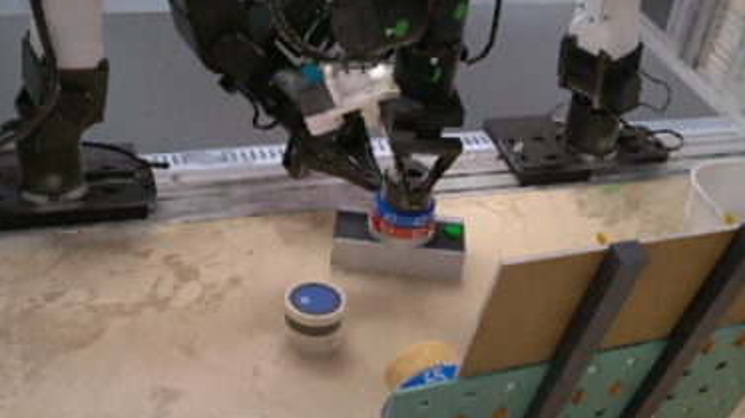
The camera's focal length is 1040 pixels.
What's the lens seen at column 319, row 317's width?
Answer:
54 mm
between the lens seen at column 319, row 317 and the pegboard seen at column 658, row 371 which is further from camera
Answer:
the lens
